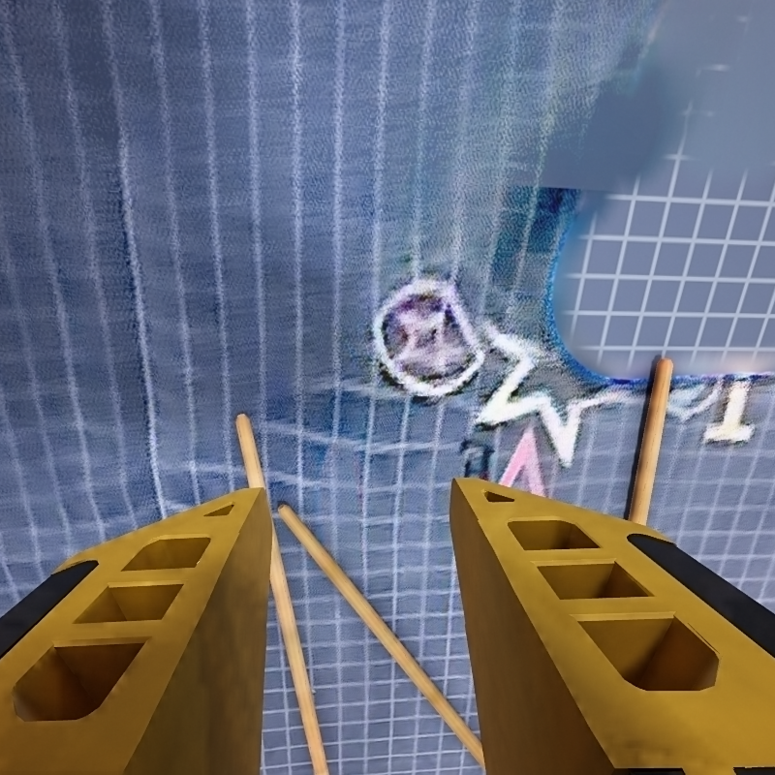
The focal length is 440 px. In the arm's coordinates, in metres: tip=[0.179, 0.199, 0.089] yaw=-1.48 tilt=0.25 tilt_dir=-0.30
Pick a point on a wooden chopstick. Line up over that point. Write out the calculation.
Wooden chopstick: at (303, 688)
Where the gripper would land: (337, 392)
Error right in the picture ≈ -0.025 m
Error up in the picture ≈ -0.139 m
Picture right, in the arm's axes = (cos(yaw), sin(yaw)) = (cos(-1.48), sin(-1.48)) = (0.091, -0.996)
Picture up, in the arm's axes = (-sin(yaw), cos(yaw)) = (0.996, 0.091)
Move = error right × picture right + error up × picture up = -0.025 × (0.091, -0.996) + (-0.139) × (0.996, 0.091) = (-0.141, 0.012) m
New position = tip + move = (0.179, 0.199) + (-0.141, 0.012) = (0.038, 0.211) m
Distance to move = √((-0.141)² + 0.012²) = 0.142 m
Lined up already (within 0.02 m)? 0.142 ≥ 0.02, so no
